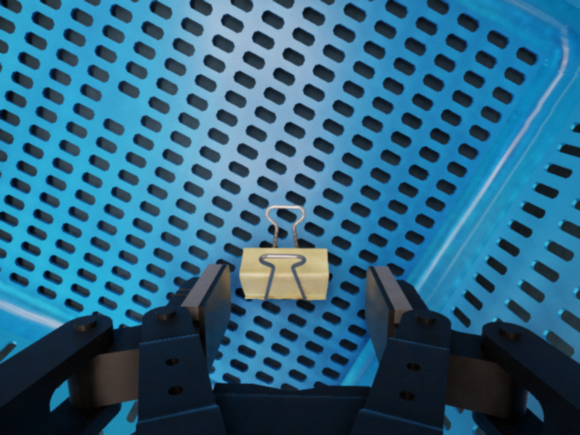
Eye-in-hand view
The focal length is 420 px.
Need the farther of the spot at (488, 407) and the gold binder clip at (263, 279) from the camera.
The gold binder clip at (263, 279).
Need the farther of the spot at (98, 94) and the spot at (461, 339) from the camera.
The spot at (98, 94).
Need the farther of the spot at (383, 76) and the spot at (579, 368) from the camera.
The spot at (383, 76).
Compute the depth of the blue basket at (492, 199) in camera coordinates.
15.6 cm.
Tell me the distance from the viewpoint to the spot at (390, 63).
14.8 cm.
